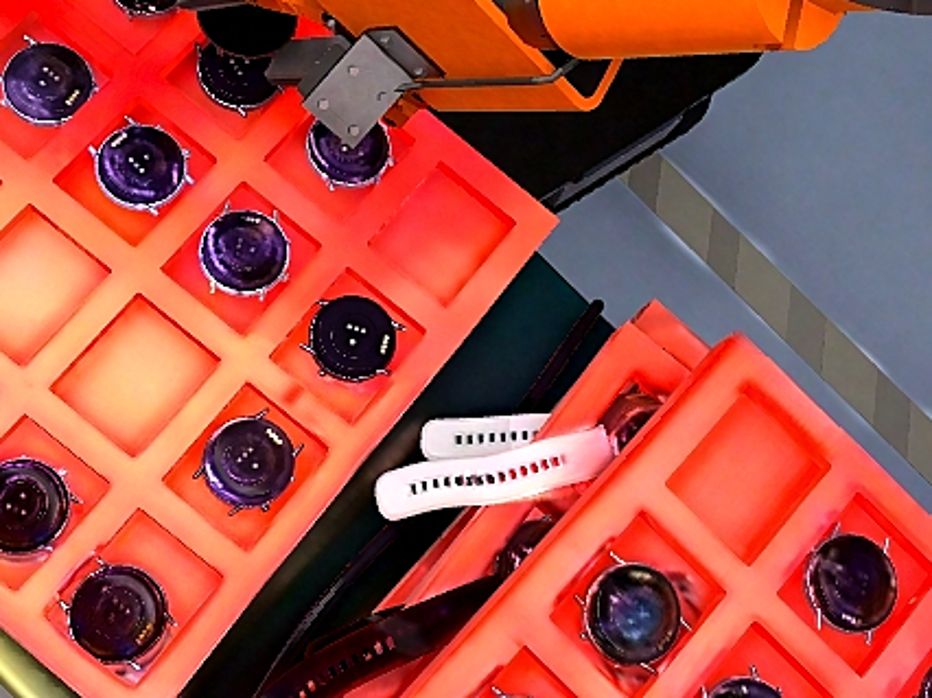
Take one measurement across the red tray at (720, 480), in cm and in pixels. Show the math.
Actual span ≈ 14.4 cm
Opposite edges: (758, 347), (758, 673)
Span in pixels = 673 − 347 = 326 px
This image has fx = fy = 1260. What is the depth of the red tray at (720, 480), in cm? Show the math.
Depth = focal length × actual span ÷ span in pixels = 1260 × 14.4 ÷ 326 = 55.7 cm
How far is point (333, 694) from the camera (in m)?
0.525
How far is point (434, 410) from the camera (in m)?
0.645
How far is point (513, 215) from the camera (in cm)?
66.0
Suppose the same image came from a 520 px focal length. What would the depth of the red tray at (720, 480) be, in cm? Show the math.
Depth = focal length × actual span ÷ span in pixels = 520 × 14.4 ÷ 326 = 23.0 cm
